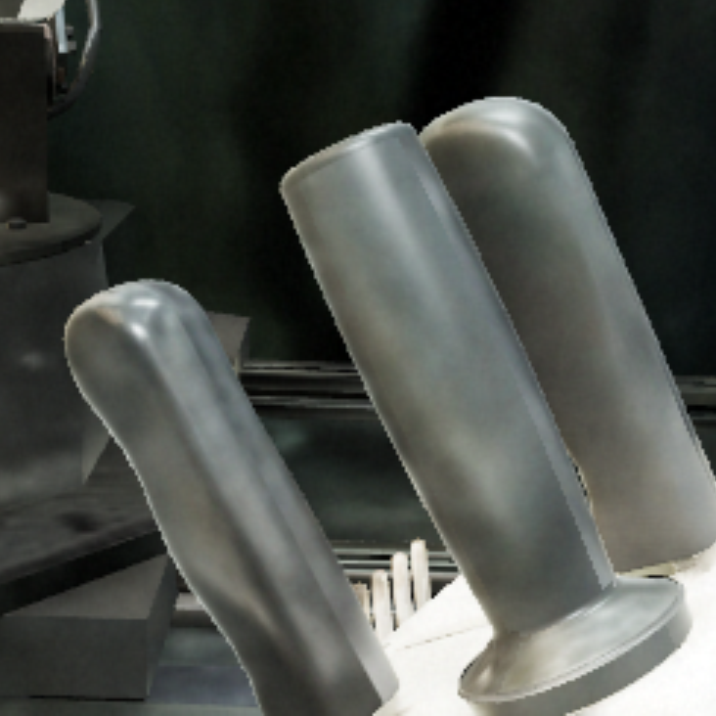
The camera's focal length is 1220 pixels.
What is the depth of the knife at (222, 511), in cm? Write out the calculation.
Real size ≈ 1.5 cm
Opposite edges: (165, 542), (290, 475)
Apparent size = sqrt((290 - 165)^2 + (542 - 475)^2) = 142 px
Depth = focal length * real size / apparent size = 1220 * 1.5 / 142 = 12.9 cm
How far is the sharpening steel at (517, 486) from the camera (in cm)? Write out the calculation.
Real size ≈ 5.5 cm
Opposite edges: (389, 123), (594, 704)
Apparent size = sqrt((594 - 389)^2 + (704 - 123)^2) = 616 px
Depth = focal length * real size / apparent size = 1220 * 5.5 / 616 = 10.9 cm
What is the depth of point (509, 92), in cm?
50.4
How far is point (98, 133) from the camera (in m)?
0.545
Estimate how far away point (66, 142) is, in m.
0.548
